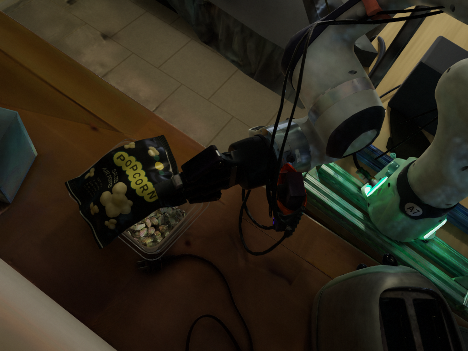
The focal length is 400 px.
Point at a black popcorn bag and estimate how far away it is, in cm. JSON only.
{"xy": [129, 185], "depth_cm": 58.0}
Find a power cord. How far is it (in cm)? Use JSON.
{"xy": [150, 267], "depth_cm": 66.6}
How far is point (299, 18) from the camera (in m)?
1.828
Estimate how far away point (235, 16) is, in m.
2.037
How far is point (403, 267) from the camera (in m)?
0.588
